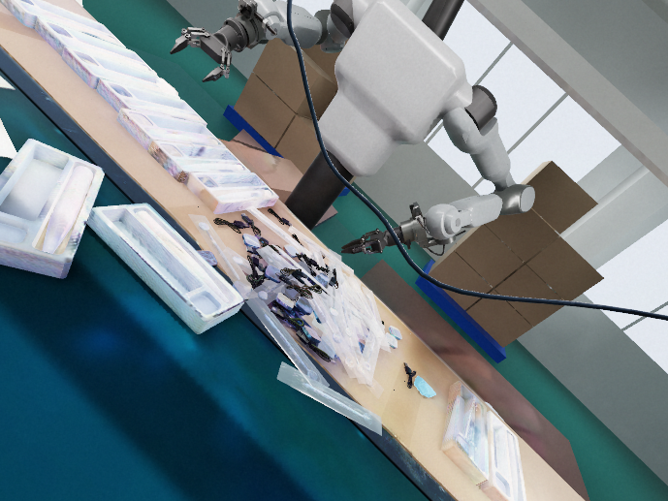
- What depth would a depth sensor at the camera report for the long translucent plastic sachet located at <282, 336>?
- Roughly 24.9 inches
- What's the camera depth reading for the black cable located at <289, 7>?
- Roughly 21.1 inches
- which one is more distant the point at <188, 344> or the point at <130, 229>
- The point at <130, 229>
- Which of the point at <220, 277> or the point at <130, 335> is the shorter distance from the camera?
- The point at <130, 335>
- How far off is the point at <143, 113> from whoever took this picture?
- Roughly 35.0 inches
- How far back from the lens is the point at <349, 142>?
- Roughly 40.0 inches
- How far from the camera would you say the point at <370, 119> is?
- Roughly 38.6 inches
